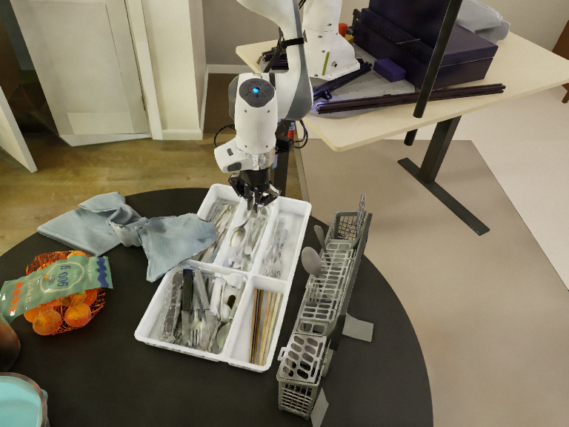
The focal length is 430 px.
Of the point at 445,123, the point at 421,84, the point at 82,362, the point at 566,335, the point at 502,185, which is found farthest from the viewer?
the point at 502,185

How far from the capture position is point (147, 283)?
40.20 inches

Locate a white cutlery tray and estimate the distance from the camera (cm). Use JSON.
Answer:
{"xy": [238, 340], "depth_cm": 93.0}

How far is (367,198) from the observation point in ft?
7.767

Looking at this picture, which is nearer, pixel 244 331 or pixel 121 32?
pixel 244 331

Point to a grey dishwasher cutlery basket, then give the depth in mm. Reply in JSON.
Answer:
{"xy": [341, 270], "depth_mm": 899}

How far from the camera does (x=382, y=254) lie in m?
2.087

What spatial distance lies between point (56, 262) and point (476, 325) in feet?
5.396

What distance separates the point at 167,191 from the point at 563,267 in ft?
6.394

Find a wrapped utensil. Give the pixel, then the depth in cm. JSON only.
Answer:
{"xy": [172, 290], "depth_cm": 97.0}

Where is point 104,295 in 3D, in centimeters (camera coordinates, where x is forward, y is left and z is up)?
(99.0, 41.6, -19.0)

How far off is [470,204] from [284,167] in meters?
1.219

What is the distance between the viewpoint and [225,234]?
113.1cm

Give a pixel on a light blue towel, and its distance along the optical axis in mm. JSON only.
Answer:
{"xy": [106, 212], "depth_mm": 1169}

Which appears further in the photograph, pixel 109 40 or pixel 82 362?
pixel 109 40

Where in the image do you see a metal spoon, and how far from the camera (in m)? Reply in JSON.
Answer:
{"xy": [308, 263], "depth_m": 0.893}

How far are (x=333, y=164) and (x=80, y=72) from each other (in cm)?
149.6

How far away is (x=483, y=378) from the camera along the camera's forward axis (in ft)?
5.497

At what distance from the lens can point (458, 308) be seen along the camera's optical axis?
189.9 centimetres

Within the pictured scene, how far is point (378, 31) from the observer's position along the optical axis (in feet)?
5.080

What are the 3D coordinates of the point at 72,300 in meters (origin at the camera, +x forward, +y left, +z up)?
(0.907, 0.450, -0.185)

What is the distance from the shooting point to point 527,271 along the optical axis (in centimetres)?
207.4
